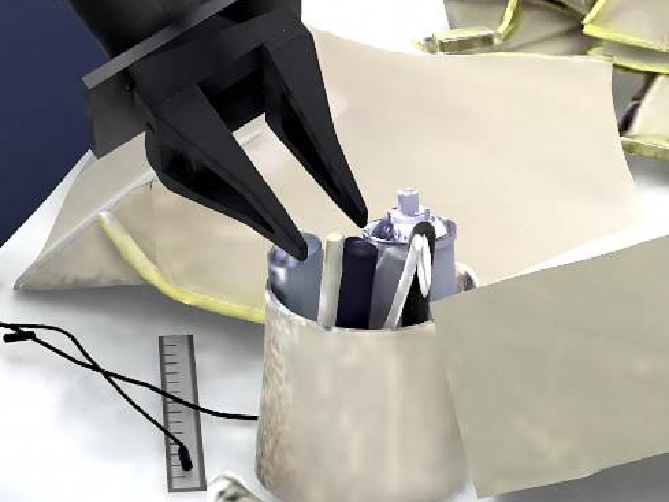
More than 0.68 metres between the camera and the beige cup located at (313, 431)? yes
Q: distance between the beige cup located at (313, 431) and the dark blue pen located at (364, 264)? approx. 0.08 metres
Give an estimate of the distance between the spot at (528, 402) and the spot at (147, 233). approx. 0.32 metres
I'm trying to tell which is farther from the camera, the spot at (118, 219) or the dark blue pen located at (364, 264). the spot at (118, 219)
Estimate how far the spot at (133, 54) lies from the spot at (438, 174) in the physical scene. approx. 0.33 metres
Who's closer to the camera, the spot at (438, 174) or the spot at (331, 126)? the spot at (331, 126)
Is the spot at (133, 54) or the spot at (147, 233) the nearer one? the spot at (133, 54)
